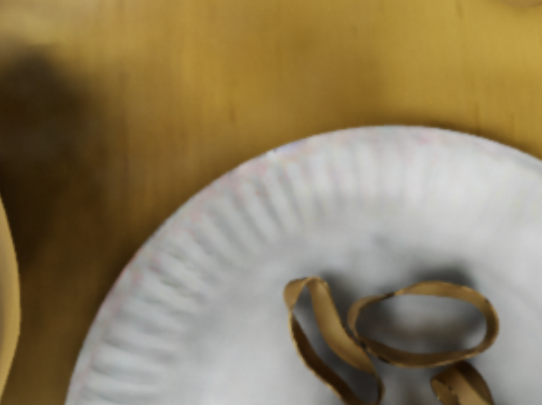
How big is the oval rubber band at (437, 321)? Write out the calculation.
Actual size ≈ 4.7 cm
Opposite edges: (358, 341), (494, 307)
Size in pixels = √((494 − 358)² + (341 − 307)²) = 140 px
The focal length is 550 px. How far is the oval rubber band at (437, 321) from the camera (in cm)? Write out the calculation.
Depth = focal length × actual size / size in pixels = 550 × 4.7 / 140 = 18.5 cm
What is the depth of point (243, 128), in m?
0.216
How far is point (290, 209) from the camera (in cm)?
20.1
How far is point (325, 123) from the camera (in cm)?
21.7
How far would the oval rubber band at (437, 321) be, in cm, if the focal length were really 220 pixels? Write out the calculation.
Depth = focal length × actual size / size in pixels = 220 × 4.7 / 140 = 7.4 cm
